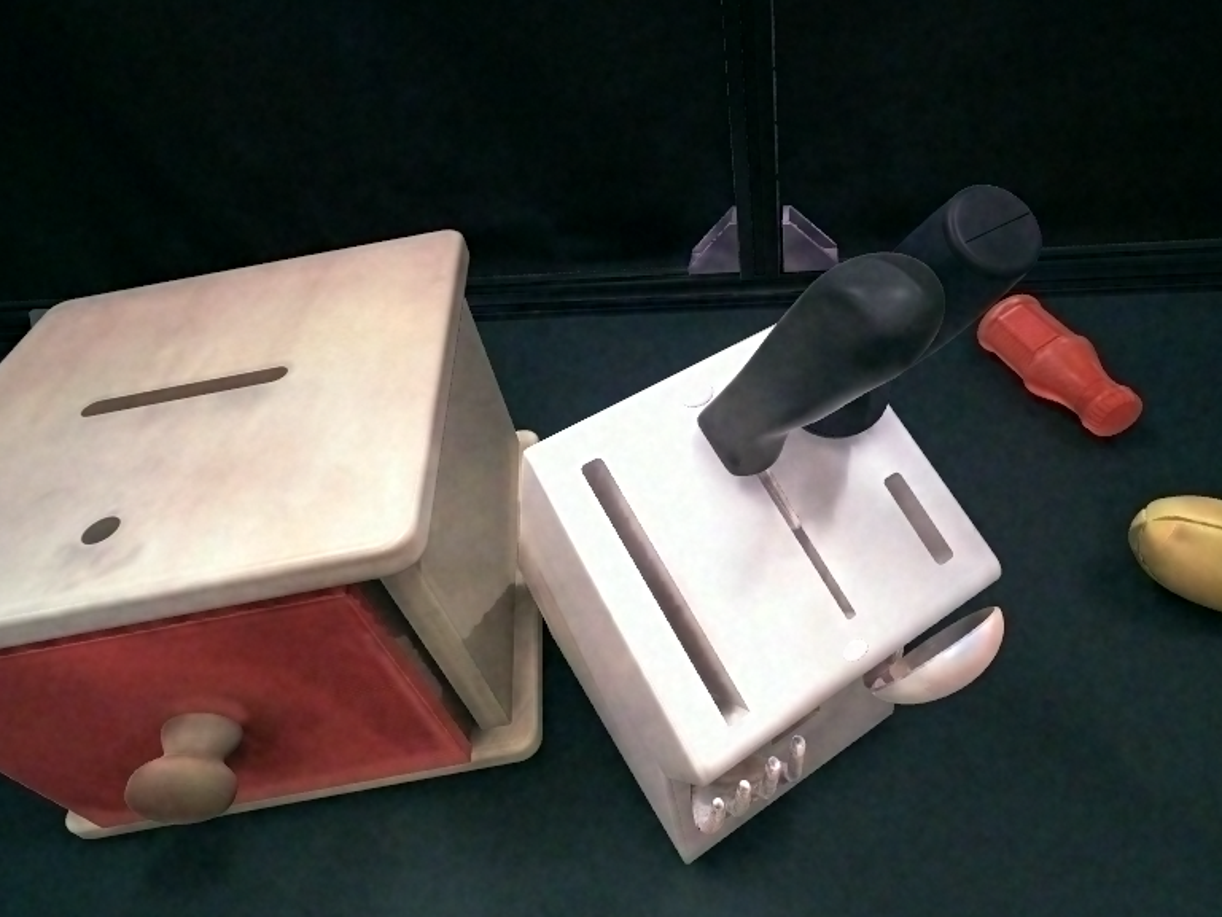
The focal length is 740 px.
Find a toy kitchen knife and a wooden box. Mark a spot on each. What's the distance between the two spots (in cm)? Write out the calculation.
Toy kitchen knife: pixel (861, 349), depth ≈ 9.1 cm
Wooden box: pixel (128, 465), depth ≈ 19.0 cm
Difference across the image ≈ 16.4 cm
Depth difference = 19.0 − 9.1 = 9.9 cm
Straight-line distance = √(difference across the image² + depth difference²) = √(16.4² + 9.9²) = 19.2 cm
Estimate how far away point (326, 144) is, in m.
0.389
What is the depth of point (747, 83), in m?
0.323
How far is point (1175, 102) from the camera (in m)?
0.322
